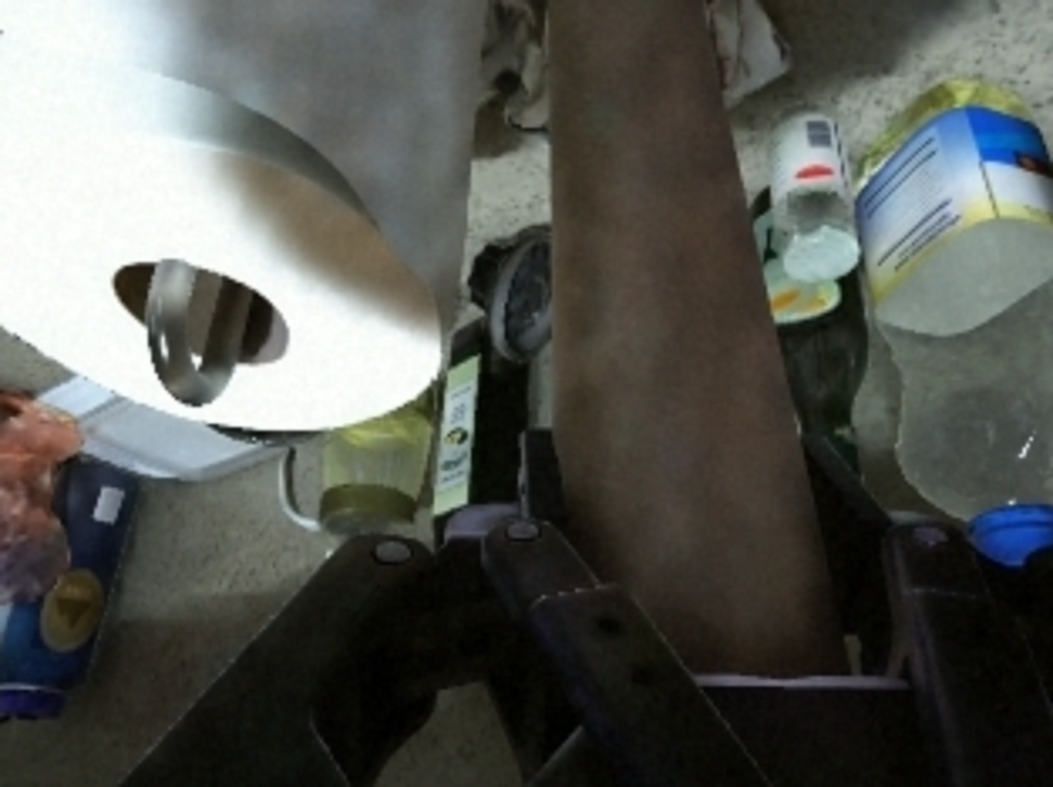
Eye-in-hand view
[INFO] the small white container located at column 802, row 136 ↔ the large plastic bottle located at column 990, row 200 distance (cm): 10.8
[INFO] the small white container located at column 802, row 136_width (cm): 4.4
